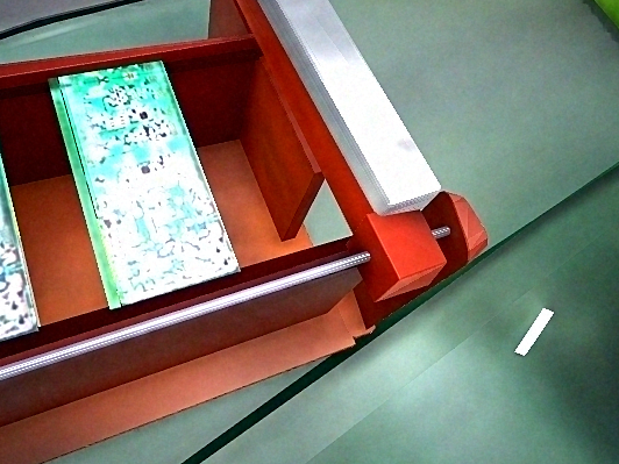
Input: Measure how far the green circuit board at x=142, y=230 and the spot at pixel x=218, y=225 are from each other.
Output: 44 mm
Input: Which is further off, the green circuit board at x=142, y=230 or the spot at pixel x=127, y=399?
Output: the spot at pixel x=127, y=399
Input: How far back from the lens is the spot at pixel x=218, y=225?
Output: 274 mm
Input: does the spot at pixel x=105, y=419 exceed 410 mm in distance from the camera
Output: no
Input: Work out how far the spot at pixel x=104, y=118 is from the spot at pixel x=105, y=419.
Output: 205 mm
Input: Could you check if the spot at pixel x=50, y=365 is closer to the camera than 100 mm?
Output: no
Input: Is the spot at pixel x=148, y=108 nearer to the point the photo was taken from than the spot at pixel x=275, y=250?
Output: yes
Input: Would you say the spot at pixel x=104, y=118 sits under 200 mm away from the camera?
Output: no
